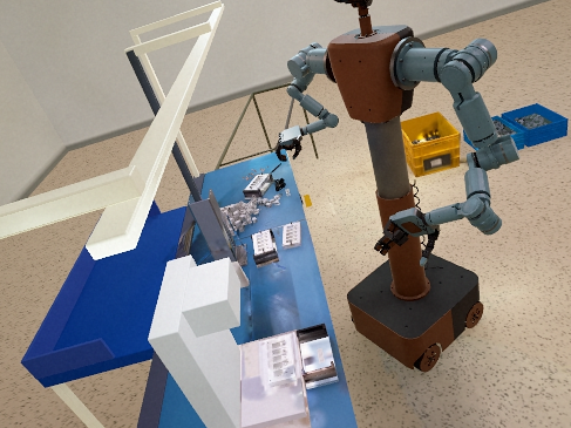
1. Compute the norm of the vector from the grey metal stand at <222, 243> to the white slotted plate at <291, 239>.
Looks like 0.29 metres.
2. Compute the norm of the vector from the spot at <441, 215> to the white jig plate at <259, 242>.
Looks like 0.78 metres.
3. Compute the norm of the vector from the spot at <381, 331> to the press at <216, 379>.
Looks like 1.17 metres.
4. Compute the norm of the vector from the spot at <314, 330> to the spot at <392, 355>.
Looks like 0.95 metres.
